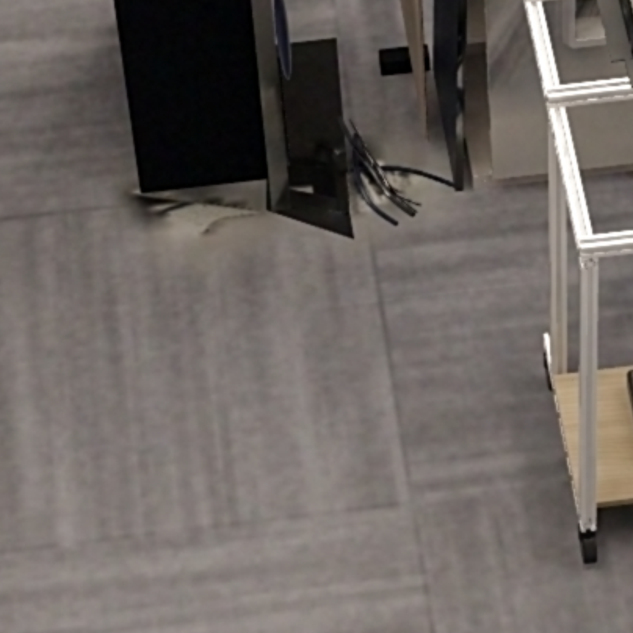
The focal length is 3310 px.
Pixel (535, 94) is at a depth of 15.3 ft.
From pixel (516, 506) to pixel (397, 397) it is 0.8 ft.
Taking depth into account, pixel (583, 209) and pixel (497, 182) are 2.7 ft apart.
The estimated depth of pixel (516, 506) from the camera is 14.6 ft.
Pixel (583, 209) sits 13.1 ft from the camera.
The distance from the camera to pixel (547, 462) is 14.7 ft.
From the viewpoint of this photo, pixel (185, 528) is 14.6 ft away.
